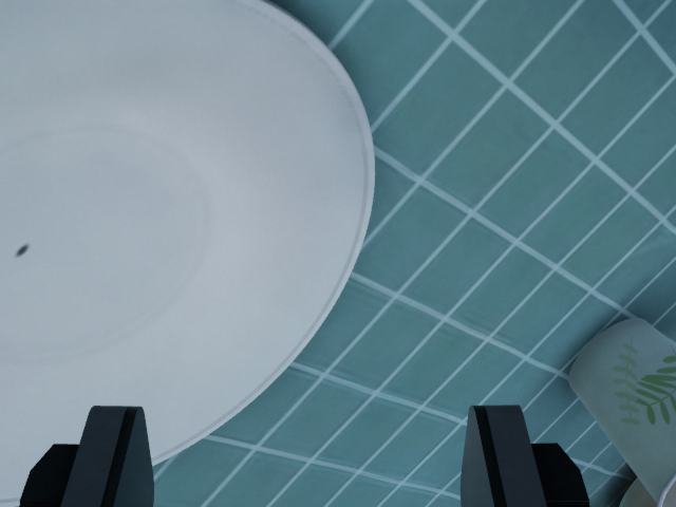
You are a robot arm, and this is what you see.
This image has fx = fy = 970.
Quick sanity check: the white paper cup at <645, 401> more than 900 millimetres out from the camera?
Answer:
Nope
Which has more distance from the camera: point <464, 333> or point <334, 109>?
Answer:
point <464, 333>
what is distance of point <201, 411> to the camera
Use millimetres. Leave out the unit.
Answer:
369
Which is farther away in this picture, point <621, 40> or point <675, 408>?
Answer:
point <675, 408>
